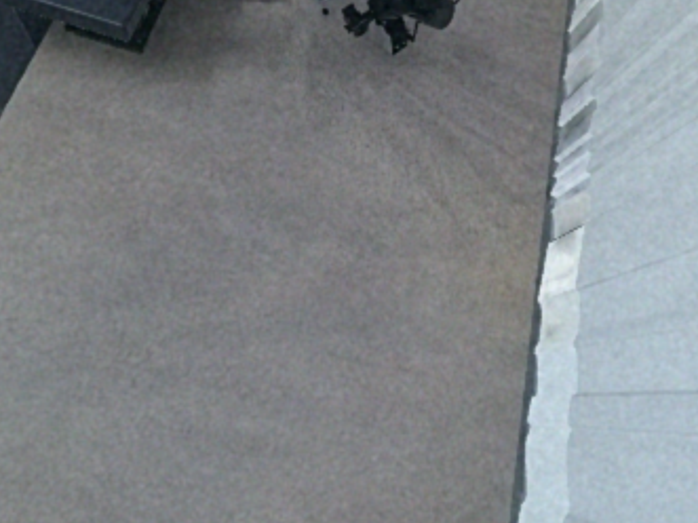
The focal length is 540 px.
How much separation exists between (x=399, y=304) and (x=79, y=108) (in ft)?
2.092

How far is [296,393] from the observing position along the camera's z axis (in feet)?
3.030

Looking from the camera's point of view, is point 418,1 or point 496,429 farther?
point 496,429

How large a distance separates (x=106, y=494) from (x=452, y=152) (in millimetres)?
778

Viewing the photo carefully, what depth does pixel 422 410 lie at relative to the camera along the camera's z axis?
0.947m

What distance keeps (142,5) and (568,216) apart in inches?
33.85

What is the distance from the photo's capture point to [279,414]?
91.3cm

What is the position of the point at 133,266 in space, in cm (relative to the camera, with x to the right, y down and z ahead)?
(-32.0, -0.1, 92.9)

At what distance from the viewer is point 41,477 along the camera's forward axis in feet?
2.802

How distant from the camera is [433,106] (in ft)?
3.567

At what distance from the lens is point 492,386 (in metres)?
0.974

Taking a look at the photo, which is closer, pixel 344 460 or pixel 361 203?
pixel 344 460

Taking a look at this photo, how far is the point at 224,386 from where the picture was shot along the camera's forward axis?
2.987ft

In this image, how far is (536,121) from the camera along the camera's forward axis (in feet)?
3.685

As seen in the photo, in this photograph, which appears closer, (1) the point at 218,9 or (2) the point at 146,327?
(2) the point at 146,327

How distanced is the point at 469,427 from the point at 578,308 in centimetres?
27.8

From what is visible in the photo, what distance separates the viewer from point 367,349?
37.62 inches

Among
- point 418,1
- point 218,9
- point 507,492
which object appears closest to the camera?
point 418,1

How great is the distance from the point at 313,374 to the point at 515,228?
1.552ft

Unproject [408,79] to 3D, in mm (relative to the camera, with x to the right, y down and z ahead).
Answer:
(134, -387, 1093)

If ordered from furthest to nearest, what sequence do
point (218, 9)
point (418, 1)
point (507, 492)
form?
point (218, 9) > point (507, 492) > point (418, 1)

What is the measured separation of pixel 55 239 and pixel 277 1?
59.7 cm

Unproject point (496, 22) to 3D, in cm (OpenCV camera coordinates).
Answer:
(35.7, -56.6, 117.1)
